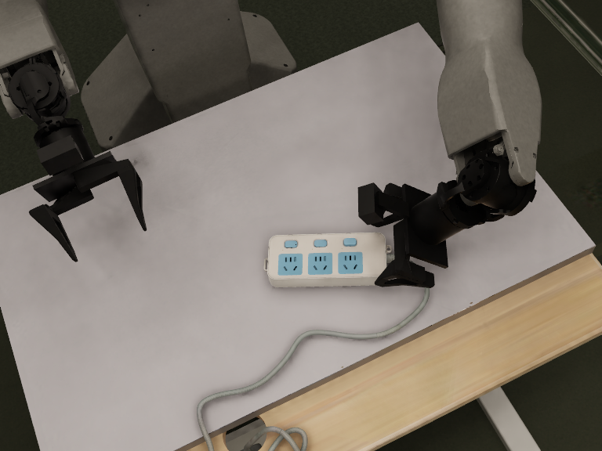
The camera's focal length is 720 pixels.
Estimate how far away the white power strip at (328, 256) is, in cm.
103.2
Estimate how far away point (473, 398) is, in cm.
95.2
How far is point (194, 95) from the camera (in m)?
1.32
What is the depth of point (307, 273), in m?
1.00
